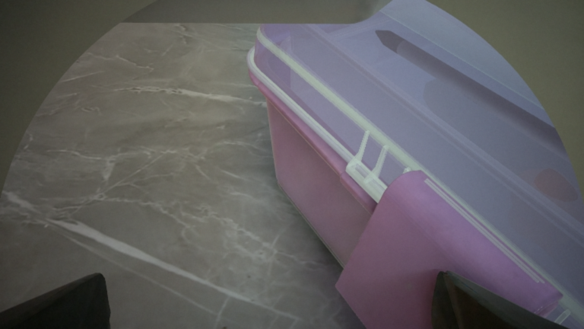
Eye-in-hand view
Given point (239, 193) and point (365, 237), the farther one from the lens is point (239, 193).
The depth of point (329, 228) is 208 millimeters.
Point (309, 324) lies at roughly 196 millimeters from the camera.
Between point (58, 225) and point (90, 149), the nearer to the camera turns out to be point (58, 225).
